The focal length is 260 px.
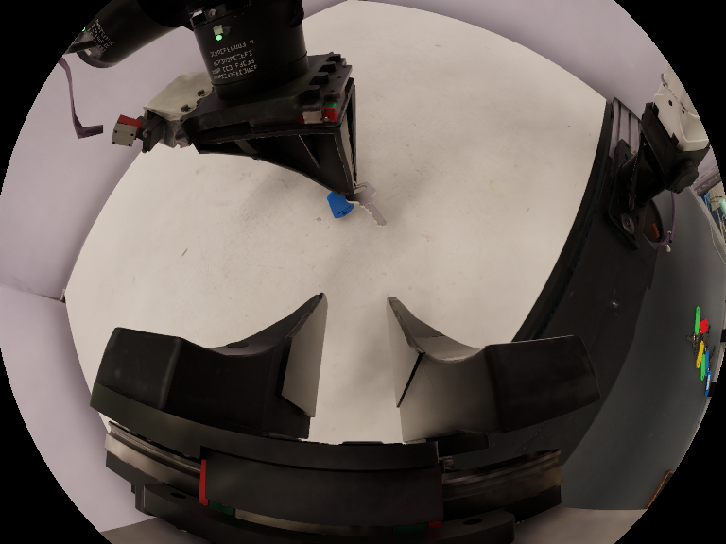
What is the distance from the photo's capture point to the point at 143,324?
0.846 feet

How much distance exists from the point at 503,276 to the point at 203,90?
287 mm

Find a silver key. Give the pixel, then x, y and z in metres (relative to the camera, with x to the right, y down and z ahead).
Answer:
(359, 197), at (-0.003, -0.058, 0.193)

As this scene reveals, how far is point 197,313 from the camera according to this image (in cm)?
24.9

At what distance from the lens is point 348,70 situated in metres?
0.119

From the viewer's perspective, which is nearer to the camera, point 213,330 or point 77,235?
point 213,330

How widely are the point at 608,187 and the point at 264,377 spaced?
42.0 centimetres

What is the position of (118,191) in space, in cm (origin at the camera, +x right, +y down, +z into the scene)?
(-51.6, -17.1, 34.3)

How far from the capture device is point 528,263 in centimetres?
21.7

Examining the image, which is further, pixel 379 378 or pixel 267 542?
pixel 379 378

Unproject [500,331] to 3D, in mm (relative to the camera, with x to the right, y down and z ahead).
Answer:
(126, 54, 207)

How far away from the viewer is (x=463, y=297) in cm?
21.9

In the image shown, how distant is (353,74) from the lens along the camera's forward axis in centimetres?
31.1

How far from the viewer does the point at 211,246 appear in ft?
0.874

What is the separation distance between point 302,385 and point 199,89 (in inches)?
7.56

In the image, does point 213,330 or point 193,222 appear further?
point 193,222

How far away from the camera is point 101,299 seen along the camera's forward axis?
0.934 feet

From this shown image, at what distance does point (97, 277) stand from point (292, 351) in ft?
1.739
